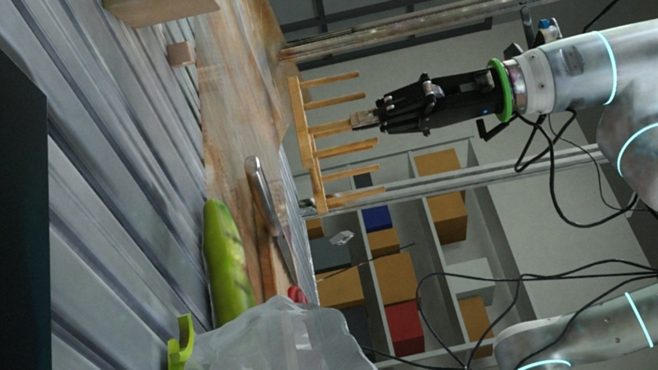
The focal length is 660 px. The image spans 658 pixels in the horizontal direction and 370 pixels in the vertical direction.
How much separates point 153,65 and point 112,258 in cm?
20.5

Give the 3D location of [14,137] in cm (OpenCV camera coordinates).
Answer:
(-10.9, -1.7, 22.9)

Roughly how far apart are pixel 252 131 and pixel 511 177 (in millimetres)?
850

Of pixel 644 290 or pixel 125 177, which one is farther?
pixel 644 290

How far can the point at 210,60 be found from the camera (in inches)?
28.36

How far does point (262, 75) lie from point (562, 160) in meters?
0.800

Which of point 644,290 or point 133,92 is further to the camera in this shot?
point 644,290

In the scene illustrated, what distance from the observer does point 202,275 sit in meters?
0.484

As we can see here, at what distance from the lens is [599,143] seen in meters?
0.956

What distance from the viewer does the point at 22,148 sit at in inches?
9.17

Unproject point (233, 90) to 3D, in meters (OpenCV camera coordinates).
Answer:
(-0.124, -0.122, 0.856)

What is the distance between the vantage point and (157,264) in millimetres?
382

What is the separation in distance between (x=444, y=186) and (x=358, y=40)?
497 millimetres

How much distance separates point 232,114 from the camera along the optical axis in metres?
0.803

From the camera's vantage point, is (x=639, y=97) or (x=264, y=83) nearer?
(x=639, y=97)

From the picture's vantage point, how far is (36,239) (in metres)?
0.229

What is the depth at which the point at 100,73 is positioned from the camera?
0.346m
